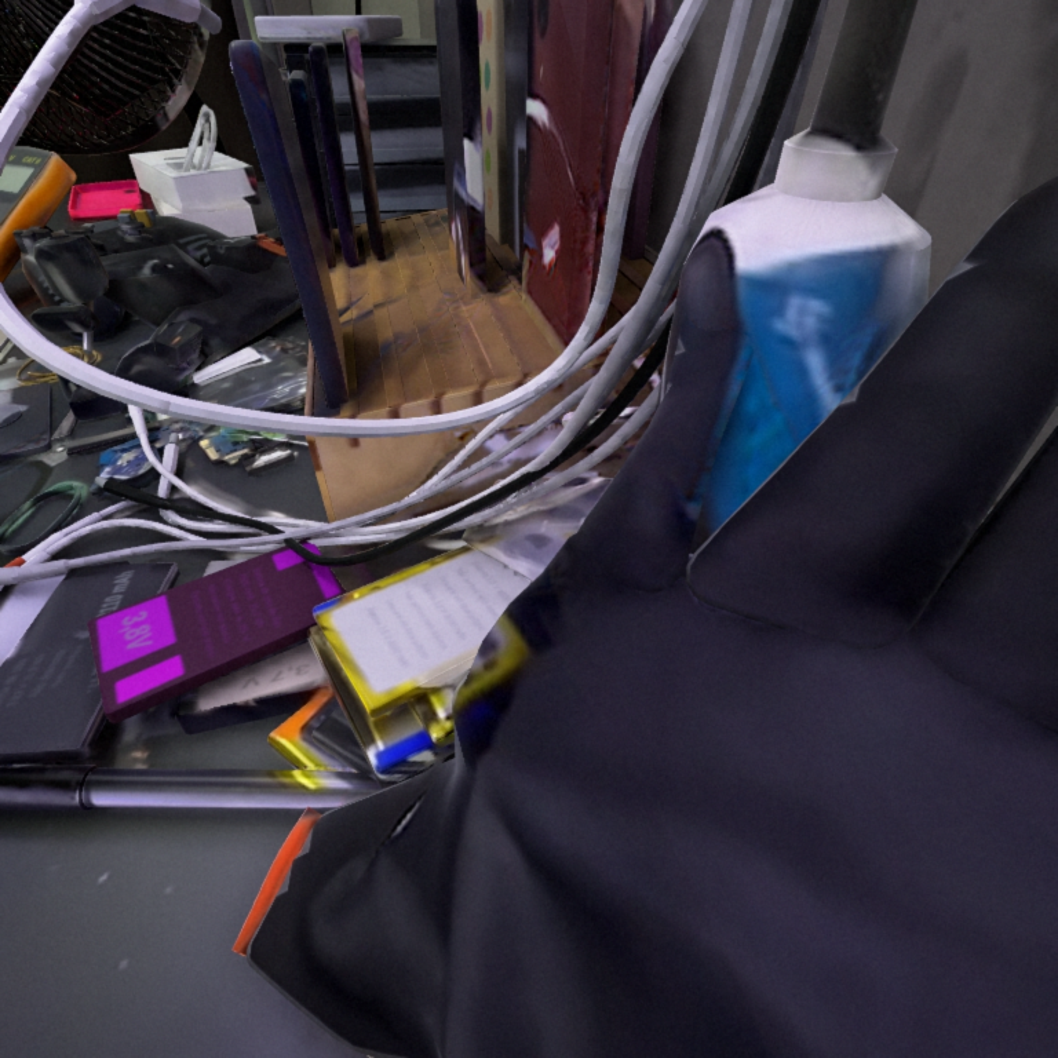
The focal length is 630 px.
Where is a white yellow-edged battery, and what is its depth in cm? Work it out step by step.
Location: (420, 609)
Endpoints: (340, 665), (515, 571)
Span in pixels = sqrt((515 - 340)**2 + (665 - 571)**2) = 199 px
Real span ~ 6.4 cm
Distance = focal length * real span / span in pixels = 630 * 6.4 / 199 = 20.3 cm
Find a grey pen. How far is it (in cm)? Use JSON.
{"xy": [149, 785], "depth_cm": 18.0}
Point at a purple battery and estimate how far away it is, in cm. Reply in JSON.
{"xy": [232, 599], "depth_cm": 22.1}
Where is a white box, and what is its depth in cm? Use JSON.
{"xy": [177, 186], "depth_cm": 57.5}
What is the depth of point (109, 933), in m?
0.161
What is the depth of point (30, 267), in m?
0.450
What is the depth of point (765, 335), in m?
0.095
